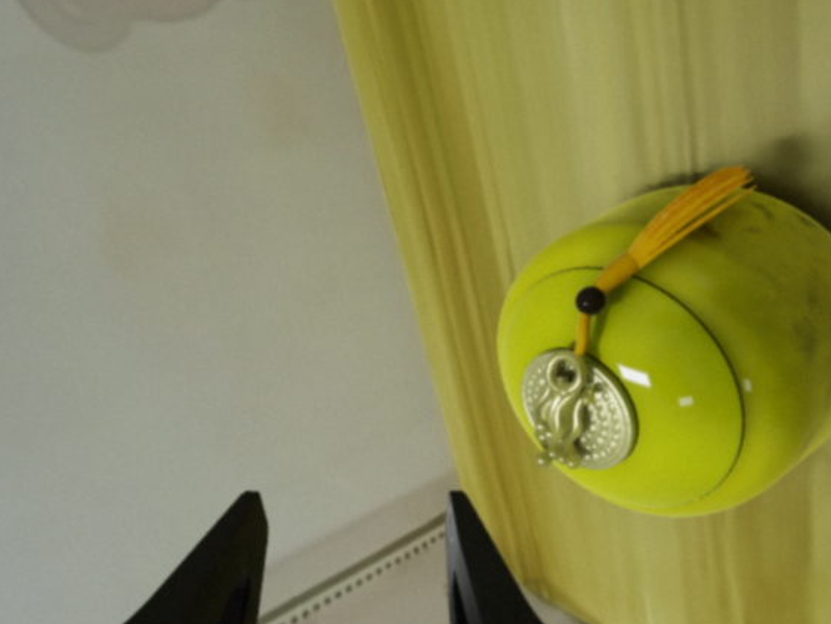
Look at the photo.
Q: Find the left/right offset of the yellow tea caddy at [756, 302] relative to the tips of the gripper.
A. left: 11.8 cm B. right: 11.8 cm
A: B
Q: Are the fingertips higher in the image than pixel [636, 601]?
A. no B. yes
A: B
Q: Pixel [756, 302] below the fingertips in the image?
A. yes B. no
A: B
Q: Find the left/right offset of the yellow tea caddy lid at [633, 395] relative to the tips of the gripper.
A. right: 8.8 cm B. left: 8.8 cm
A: A
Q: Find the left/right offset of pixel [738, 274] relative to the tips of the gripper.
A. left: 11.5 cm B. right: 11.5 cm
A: B
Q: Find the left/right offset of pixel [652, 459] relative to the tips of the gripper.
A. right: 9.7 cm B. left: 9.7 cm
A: A
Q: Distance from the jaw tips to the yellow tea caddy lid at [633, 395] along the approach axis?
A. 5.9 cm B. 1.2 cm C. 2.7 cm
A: A
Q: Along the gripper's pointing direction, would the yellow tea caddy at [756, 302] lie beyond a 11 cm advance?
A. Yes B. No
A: B
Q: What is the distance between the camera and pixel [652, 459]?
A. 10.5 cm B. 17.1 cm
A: B
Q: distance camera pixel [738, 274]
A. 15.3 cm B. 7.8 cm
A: A
